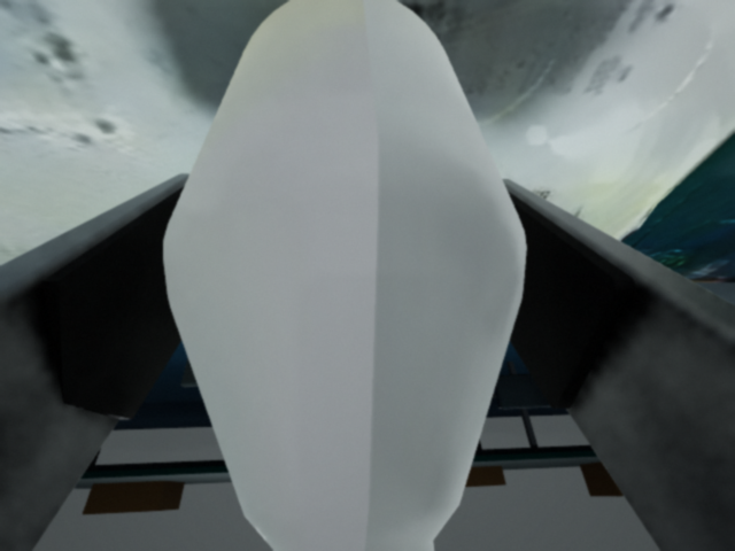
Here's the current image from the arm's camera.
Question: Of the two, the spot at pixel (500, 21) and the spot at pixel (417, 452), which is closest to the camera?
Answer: The spot at pixel (417, 452).

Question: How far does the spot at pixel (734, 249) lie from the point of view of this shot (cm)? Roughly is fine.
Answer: 28 cm.

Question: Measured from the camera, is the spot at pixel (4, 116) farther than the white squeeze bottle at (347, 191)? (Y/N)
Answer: Y.

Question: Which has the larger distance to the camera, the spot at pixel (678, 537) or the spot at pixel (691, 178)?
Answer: The spot at pixel (691, 178).

